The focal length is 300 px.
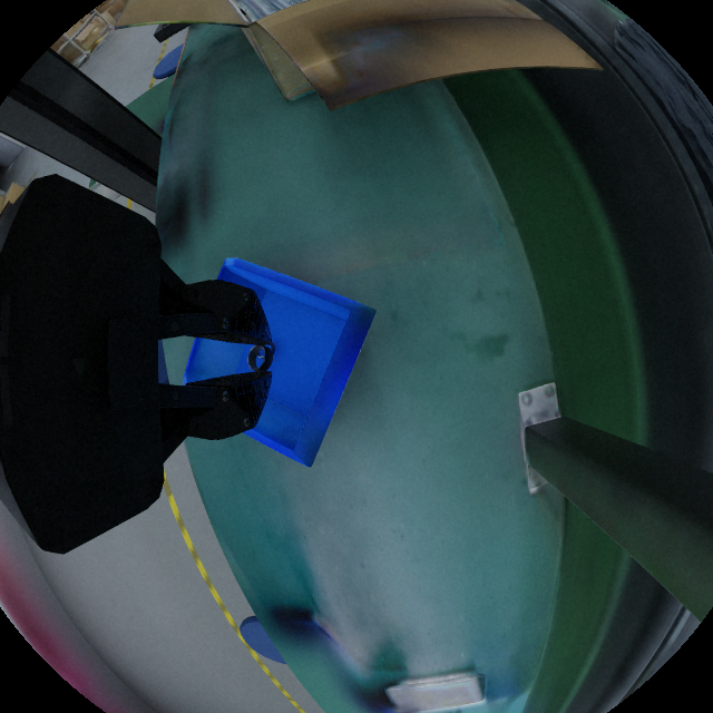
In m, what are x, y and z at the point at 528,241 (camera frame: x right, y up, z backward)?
(0.171, 0.114, -0.249)

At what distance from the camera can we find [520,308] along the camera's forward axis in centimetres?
23.9

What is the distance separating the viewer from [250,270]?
20.0 centimetres

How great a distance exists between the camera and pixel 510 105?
24.5 centimetres

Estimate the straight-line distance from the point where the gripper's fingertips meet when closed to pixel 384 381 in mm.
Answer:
105

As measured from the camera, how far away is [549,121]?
0.238 m

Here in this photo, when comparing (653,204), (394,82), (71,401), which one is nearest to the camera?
(71,401)

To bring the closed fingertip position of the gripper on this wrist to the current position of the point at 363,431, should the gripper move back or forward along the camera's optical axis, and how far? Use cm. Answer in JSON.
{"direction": "forward", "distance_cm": 5.9}

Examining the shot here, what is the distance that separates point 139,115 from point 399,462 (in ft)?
4.244

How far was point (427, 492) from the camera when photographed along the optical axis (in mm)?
251

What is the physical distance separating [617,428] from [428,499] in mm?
228

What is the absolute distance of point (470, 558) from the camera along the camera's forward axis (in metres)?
0.244

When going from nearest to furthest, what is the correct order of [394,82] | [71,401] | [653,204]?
[71,401] < [394,82] < [653,204]

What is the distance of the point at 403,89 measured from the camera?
0.249m

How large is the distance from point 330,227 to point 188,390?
21.0 centimetres

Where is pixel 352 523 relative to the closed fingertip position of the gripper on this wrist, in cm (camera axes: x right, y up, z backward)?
(5.8, -16.0, -6.1)

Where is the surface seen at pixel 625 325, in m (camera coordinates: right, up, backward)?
(0.293, 0.033, -0.234)

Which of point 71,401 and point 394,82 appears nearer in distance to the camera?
point 71,401

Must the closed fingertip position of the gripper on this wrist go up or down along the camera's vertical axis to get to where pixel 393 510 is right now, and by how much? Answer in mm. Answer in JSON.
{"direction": "down", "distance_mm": 143}

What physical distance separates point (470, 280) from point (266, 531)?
321 millimetres

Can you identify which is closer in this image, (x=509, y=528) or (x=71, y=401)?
(x=71, y=401)

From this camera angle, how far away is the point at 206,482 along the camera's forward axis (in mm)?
286

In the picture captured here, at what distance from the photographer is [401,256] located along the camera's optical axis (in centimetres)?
25.2

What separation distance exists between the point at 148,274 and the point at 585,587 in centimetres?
52.5

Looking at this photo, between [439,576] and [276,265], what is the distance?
35.7 centimetres

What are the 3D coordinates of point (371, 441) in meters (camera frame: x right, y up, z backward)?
(0.013, -0.075, -0.257)
